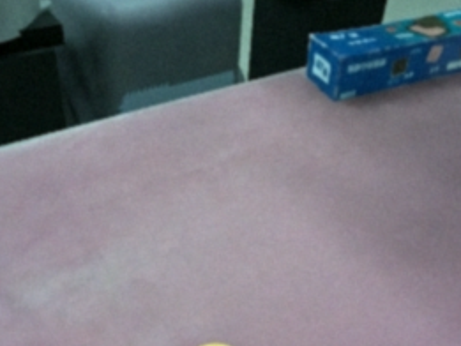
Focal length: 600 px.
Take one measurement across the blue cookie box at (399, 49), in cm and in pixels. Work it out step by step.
Physical size ≈ 7.0 cm
Endpoints: (395, 21), (406, 84)
Size in the image = √((406 − 395)² + (84 − 21)²) = 64 px
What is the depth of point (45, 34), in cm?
65.6
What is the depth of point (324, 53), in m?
0.60
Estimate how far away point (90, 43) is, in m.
0.71
